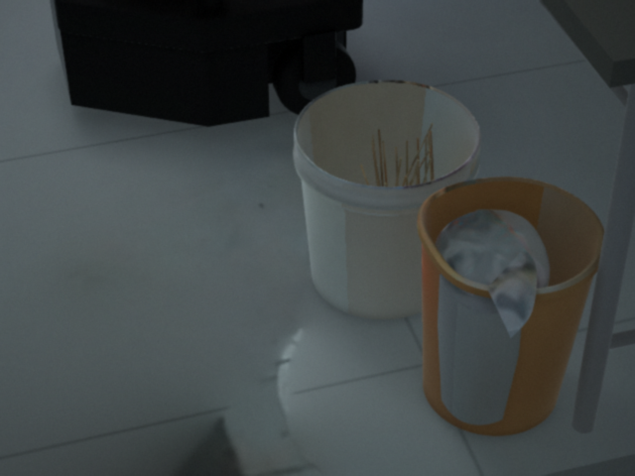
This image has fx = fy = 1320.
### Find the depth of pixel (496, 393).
~2.03m

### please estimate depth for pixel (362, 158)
~2.44m

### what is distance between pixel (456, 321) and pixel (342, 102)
~0.57m

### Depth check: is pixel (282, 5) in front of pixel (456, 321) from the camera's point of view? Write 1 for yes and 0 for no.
0

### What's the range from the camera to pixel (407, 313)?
~2.34m

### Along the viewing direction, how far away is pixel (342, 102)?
~2.35m

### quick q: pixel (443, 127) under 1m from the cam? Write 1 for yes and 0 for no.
0

